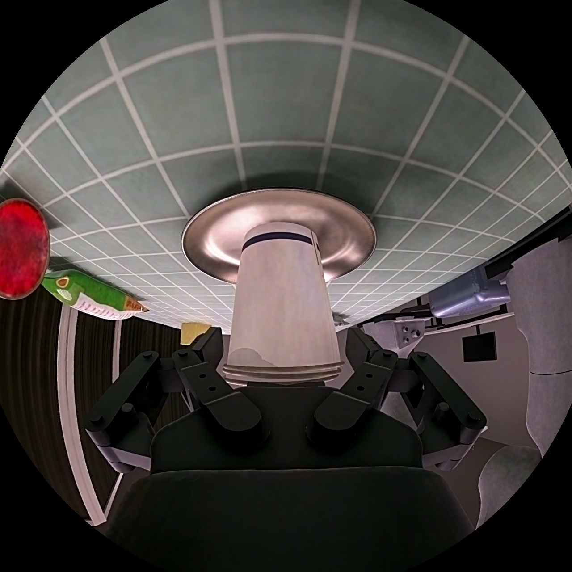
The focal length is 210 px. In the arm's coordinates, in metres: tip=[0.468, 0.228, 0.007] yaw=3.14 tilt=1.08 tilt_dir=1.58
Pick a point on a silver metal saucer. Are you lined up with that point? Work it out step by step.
Silver metal saucer: at (203, 245)
Spot straight below the gripper: (283, 265)
Error right in the picture: about -0.059 m
Error up in the picture: about 0.018 m
Picture right, in the arm's axes = (cos(yaw), sin(yaw)) = (cos(3.14), sin(3.14)) = (-1.000, 0.002)
Picture up, in the arm's axes = (-sin(yaw), cos(yaw)) = (-0.002, -1.000)
Move = error right * picture right + error up * picture up = -0.059 * (-1.000, 0.002) + 0.018 * (-0.002, -1.000) = (0.059, -0.018) m
New position = tip + move = (0.468, 0.228) + (0.059, -0.018) = (0.527, 0.210) m
Length of the move = sqrt(0.059^2 + (-0.018)^2) = 0.062 m
Lined up (within 0.02 m)? 0.062 >= 0.02, so no
